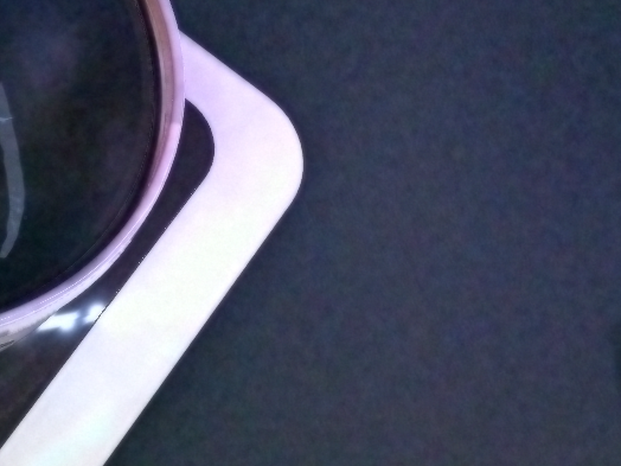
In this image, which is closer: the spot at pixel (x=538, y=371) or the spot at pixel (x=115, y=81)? The spot at pixel (x=115, y=81)
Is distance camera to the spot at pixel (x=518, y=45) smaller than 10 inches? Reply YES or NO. NO
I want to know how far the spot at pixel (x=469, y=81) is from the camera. Around 18.9 inches
